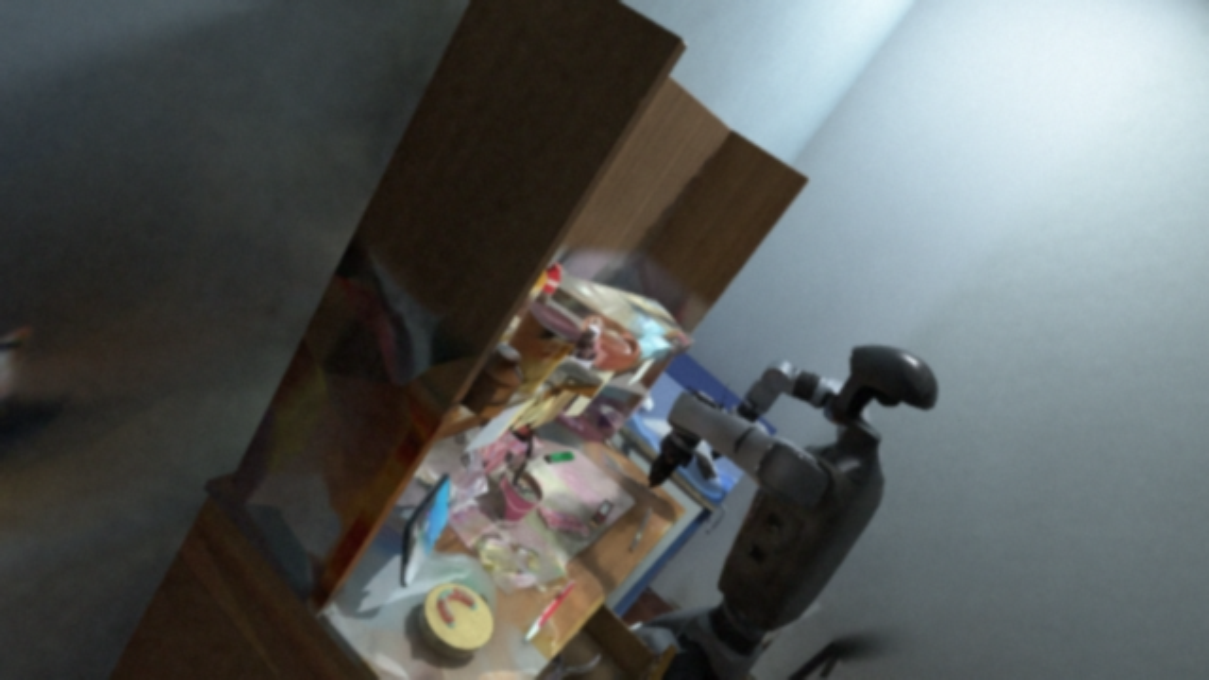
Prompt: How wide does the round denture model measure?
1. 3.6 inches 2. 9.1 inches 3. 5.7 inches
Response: 1. 3.6 inches

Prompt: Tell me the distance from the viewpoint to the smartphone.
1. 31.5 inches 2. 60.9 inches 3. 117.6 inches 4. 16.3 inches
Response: 1. 31.5 inches

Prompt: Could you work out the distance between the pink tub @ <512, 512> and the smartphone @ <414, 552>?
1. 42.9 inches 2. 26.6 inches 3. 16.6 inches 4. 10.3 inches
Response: 4. 10.3 inches

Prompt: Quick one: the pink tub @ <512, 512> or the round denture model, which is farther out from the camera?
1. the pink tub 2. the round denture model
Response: 1. the pink tub

